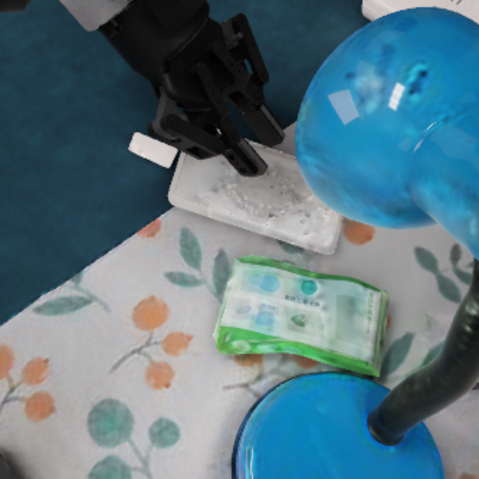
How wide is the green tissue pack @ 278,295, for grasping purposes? 66 mm.
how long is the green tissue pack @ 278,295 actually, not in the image 125 mm.
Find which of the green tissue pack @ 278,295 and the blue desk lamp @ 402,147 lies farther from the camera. The green tissue pack.
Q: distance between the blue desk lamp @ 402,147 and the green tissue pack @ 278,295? 214 mm.
